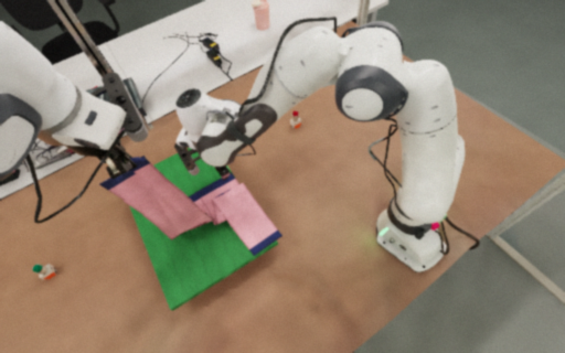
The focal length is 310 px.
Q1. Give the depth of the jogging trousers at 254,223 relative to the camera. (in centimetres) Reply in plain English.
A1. By my estimate, the jogging trousers at 254,223 are 98.9 centimetres from the camera.

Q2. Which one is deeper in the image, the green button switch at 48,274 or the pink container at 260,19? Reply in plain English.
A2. Seen from the camera, of the pink container at 260,19 and the green button switch at 48,274 the further one is the pink container.

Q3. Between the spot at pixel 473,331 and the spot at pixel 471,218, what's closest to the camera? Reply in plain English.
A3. From the camera's viewpoint, the closer of the spot at pixel 473,331 and the spot at pixel 471,218 is the spot at pixel 471,218.

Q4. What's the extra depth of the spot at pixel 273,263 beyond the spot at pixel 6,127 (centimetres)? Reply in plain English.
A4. The offset in depth of the spot at pixel 273,263 relative to the spot at pixel 6,127 is 67.5 centimetres.

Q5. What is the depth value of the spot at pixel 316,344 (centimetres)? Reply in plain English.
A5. The spot at pixel 316,344 appears at a camera distance of 87.0 centimetres.

